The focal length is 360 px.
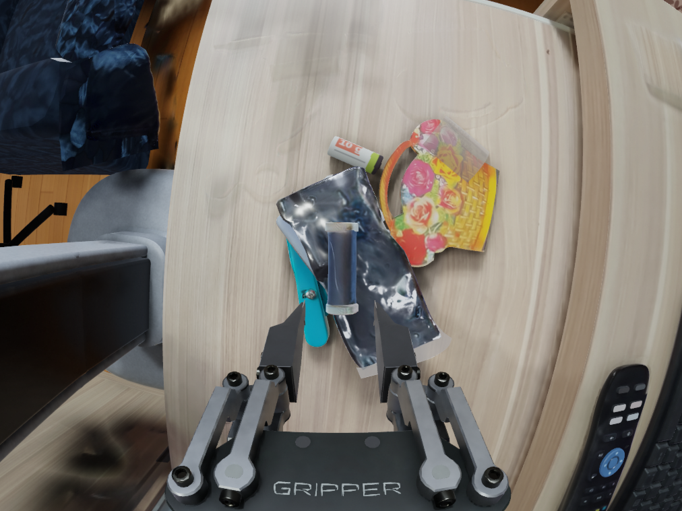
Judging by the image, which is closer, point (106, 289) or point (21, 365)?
point (21, 365)

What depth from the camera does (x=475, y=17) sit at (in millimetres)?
256

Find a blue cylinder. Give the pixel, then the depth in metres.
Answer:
(344, 295), 0.213 metres

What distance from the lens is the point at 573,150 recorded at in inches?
10.29

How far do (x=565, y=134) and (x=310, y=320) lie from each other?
27.1cm

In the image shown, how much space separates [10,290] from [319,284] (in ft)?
1.051

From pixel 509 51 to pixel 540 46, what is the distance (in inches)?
1.52

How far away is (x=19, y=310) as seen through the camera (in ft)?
0.857

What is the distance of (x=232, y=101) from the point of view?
26.3 centimetres

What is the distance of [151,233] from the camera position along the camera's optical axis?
2.353ft

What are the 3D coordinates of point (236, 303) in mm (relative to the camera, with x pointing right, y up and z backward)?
(-83, -38, -271)

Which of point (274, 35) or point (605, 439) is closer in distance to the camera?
point (605, 439)

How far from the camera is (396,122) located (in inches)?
10.34

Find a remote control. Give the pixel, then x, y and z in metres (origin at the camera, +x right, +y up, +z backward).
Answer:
(602, 468), at (0.184, -0.150, -0.171)

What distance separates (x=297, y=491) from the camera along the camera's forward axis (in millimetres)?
77

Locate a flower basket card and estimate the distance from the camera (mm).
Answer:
[437, 226], 254 mm

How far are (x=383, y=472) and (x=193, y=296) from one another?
23.1 centimetres

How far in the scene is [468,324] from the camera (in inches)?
10.64

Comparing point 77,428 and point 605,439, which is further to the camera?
point 77,428

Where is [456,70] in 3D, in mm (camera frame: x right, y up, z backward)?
(97, 155, -259)
